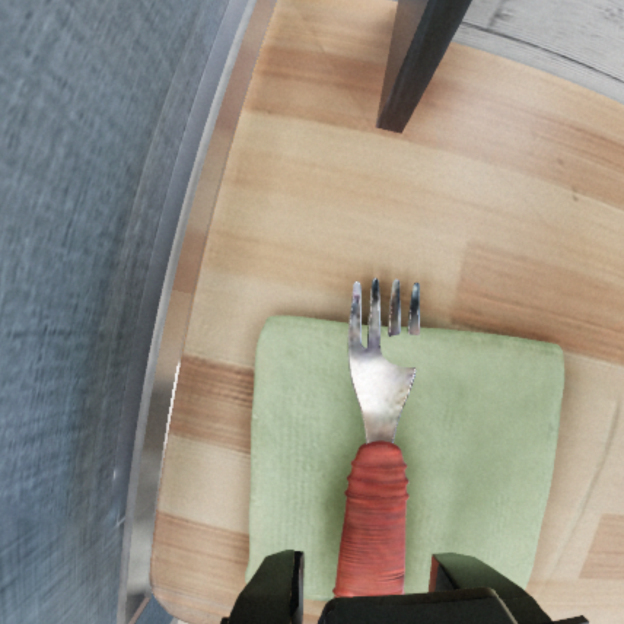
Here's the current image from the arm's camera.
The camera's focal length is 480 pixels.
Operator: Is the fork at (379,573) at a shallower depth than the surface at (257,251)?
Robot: Yes.
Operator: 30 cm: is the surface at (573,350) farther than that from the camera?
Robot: No.
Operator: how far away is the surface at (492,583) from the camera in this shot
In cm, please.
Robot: 9.8 cm.
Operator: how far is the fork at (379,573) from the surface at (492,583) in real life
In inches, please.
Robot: 2.0 in.
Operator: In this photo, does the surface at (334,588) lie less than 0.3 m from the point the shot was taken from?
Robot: Yes.
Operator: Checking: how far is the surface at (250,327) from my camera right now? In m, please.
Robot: 0.162 m.
